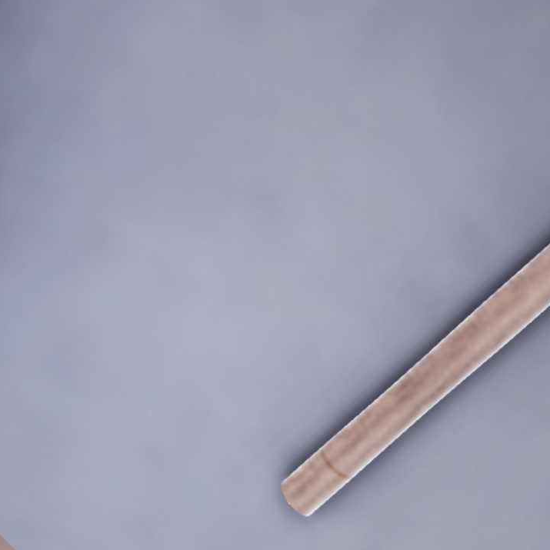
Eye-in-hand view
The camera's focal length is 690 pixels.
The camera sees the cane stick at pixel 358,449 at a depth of 0.322 m.
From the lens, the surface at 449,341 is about 0.315 m away.
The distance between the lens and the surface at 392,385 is 0.326 m.
